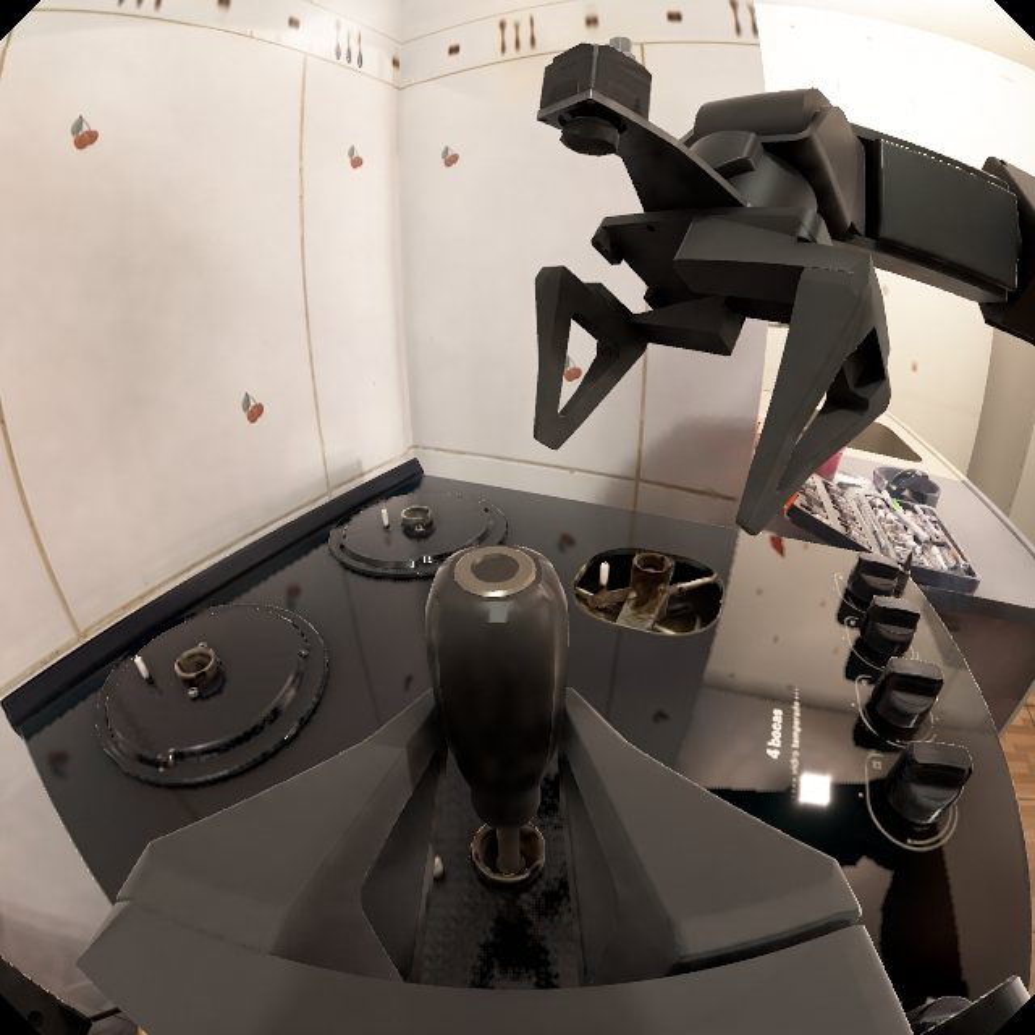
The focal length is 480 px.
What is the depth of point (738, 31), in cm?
29.8
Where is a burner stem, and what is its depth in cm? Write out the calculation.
Location: (649, 589)
Opposite edges: (633, 611), (644, 553)
Span in the image = √((644 - 633)² + (611 - 553)²) = 59 px
True span ≈ 4.4 cm
Distance = focal length · true span / span in the image = 480 · 4.4 / 59 = 35.8 cm
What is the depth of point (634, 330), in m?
0.22
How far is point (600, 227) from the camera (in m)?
0.18
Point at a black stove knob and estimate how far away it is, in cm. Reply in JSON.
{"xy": [911, 783], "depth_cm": 14.5}
